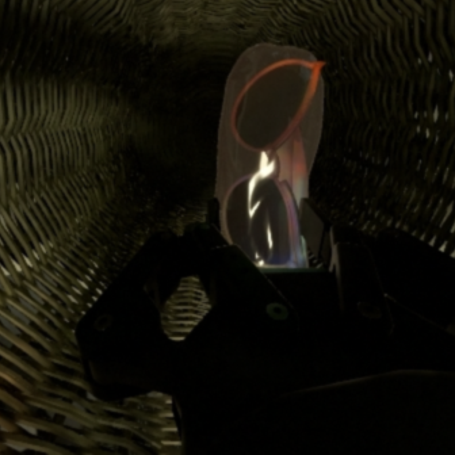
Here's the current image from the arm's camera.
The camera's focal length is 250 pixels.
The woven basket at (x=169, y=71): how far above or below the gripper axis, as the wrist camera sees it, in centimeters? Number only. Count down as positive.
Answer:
-9.3
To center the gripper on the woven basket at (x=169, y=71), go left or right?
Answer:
left
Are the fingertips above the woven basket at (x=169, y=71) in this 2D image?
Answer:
no
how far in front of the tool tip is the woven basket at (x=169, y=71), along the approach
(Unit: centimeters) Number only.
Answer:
12.2
